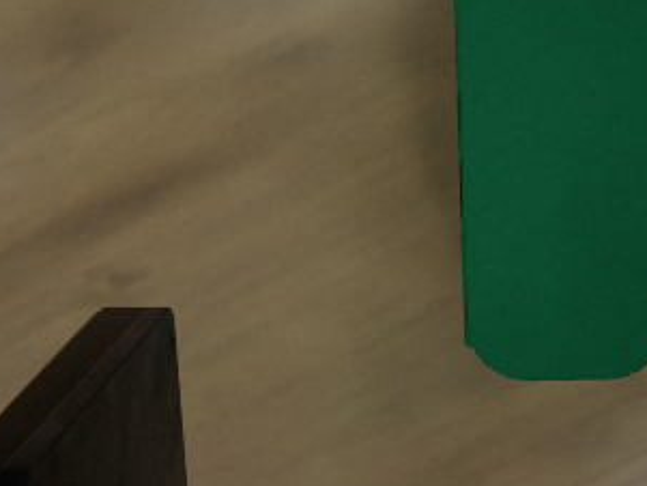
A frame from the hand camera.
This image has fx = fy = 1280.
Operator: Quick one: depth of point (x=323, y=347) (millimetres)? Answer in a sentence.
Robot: Measured from the camera, point (x=323, y=347) is 242 mm away.
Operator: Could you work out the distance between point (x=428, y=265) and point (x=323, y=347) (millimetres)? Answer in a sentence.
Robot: Point (x=323, y=347) lies at a distance from point (x=428, y=265) of about 26 mm.
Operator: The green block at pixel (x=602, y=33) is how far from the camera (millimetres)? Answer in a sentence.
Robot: The distance from the camera to the green block at pixel (x=602, y=33) is 164 mm.
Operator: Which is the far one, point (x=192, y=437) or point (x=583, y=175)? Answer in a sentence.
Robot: Looking at point (x=192, y=437) and point (x=583, y=175), the one further back is point (x=192, y=437).
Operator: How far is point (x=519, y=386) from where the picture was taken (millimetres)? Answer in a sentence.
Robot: Relative to the camera, point (x=519, y=386) sits at a depth of 238 mm.
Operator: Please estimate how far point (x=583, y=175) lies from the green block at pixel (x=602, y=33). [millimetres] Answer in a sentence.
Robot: A string stretched from point (x=583, y=175) to the green block at pixel (x=602, y=33) would measure 19 mm.
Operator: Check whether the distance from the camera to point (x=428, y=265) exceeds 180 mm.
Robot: Yes.
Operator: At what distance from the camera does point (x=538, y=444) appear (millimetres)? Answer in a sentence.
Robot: The depth at point (x=538, y=444) is 240 mm.
